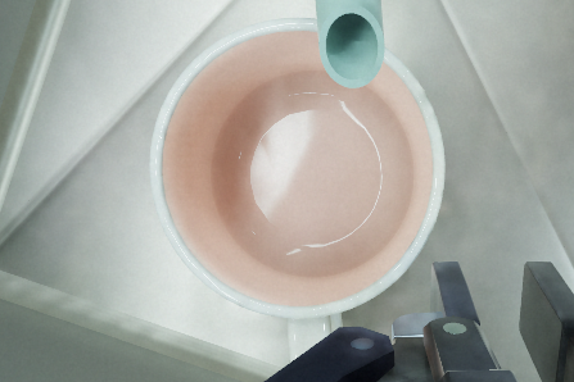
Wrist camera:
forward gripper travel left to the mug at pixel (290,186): 0.14 meters
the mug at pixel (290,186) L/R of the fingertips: left
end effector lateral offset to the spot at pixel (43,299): 0.19 meters left
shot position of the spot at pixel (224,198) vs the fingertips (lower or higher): higher
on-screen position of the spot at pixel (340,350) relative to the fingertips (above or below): below
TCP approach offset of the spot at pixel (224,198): 0.13 meters
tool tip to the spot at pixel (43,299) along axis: 0.12 meters
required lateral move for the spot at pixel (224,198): left
